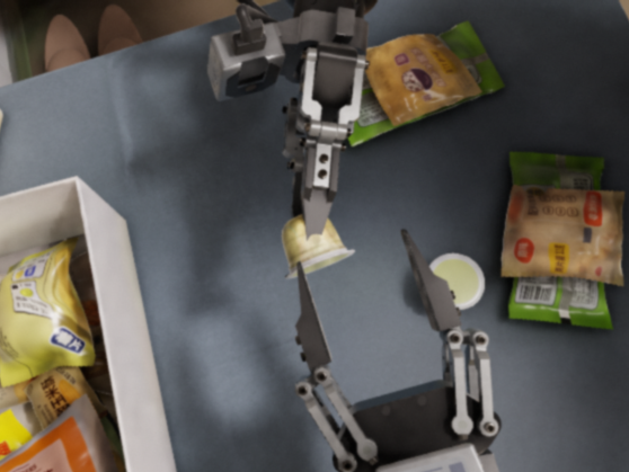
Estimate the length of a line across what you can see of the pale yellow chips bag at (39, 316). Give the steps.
True size ~ 10.0 cm
Edge pixels: (31, 255), (47, 370)
Apparent size = sqrt((47 - 31)**2 + (370 - 255)**2) = 116 px
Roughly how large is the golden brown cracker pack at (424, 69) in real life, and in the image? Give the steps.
True size ~ 8.9 cm
Edge pixels: (373, 90), (458, 57)
Apparent size = sqrt((458 - 373)**2 + (90 - 57)**2) = 91 px
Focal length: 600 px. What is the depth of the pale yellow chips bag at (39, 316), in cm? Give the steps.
Depth = focal length * true size / apparent size = 600 * 10.0 / 116 = 51.7 cm
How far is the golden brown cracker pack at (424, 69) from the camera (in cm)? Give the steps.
Depth = focal length * true size / apparent size = 600 * 8.9 / 91 = 58.7 cm
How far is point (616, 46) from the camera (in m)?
0.570
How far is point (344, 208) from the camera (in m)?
0.563
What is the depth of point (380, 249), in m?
0.550
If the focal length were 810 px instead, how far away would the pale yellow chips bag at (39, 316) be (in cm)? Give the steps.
Depth = focal length * true size / apparent size = 810 * 10.0 / 116 = 69.8 cm
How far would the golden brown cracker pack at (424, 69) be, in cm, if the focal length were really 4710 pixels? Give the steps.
Depth = focal length * true size / apparent size = 4710 * 8.9 / 91 = 460.6 cm
